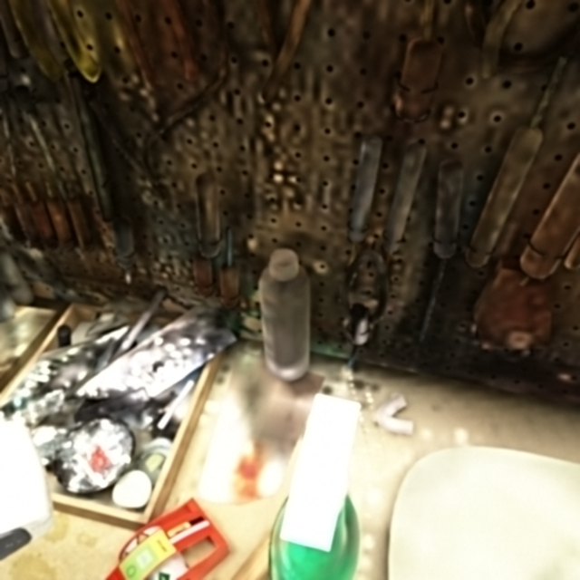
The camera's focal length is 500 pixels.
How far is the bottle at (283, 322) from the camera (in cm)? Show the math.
True size ≈ 5.0 cm
Opposite edges: (262, 322), (309, 322)
Size in the image = 309 − 262 = 47 px
Distance from the camera = focal length × true size / size in the image = 500 × 5.0 / 47 = 53.2 cm
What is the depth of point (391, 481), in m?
0.513
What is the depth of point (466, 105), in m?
0.371
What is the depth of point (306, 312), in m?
0.528
